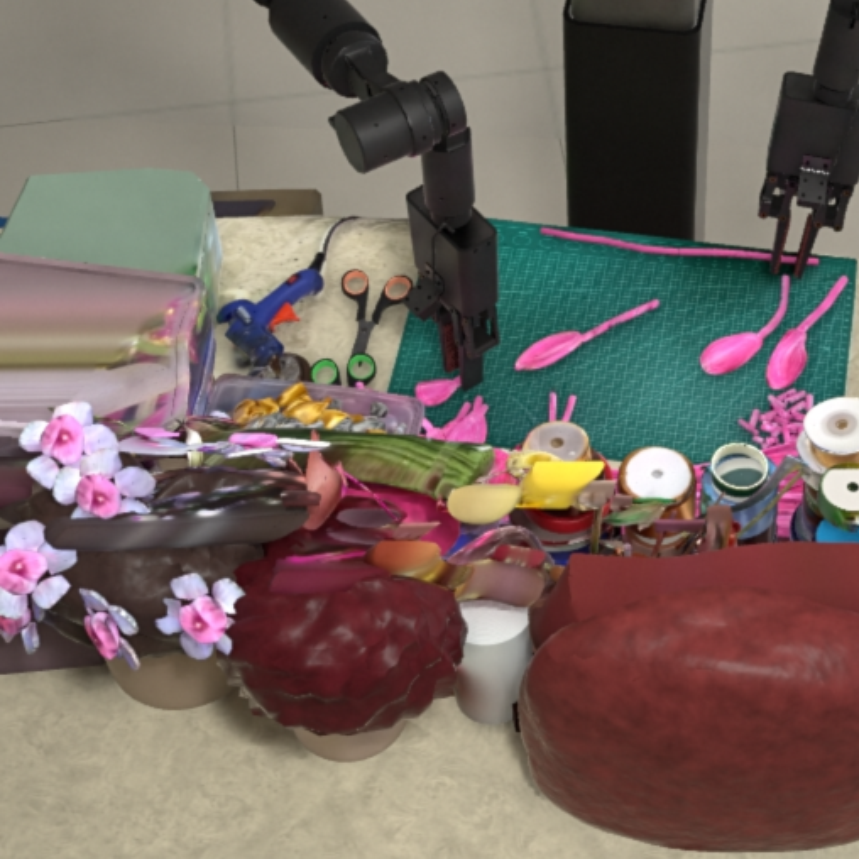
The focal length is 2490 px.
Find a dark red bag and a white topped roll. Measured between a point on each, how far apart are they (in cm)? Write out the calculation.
Dark red bag: pixel (689, 670), depth ≈ 197.0 cm
White topped roll: pixel (680, 484), depth ≈ 218.7 cm
Gap across the image ≈ 12.3 cm
Depth gap = 218.7 - 197.0 = 21.7 cm
Distance = sqrt(gap across the image^2 + depth gap^2) = sqrt(12.3^2 + 21.7^2) = 24.9 cm
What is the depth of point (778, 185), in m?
2.452
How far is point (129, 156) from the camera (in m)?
3.732
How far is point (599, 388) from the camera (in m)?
2.477
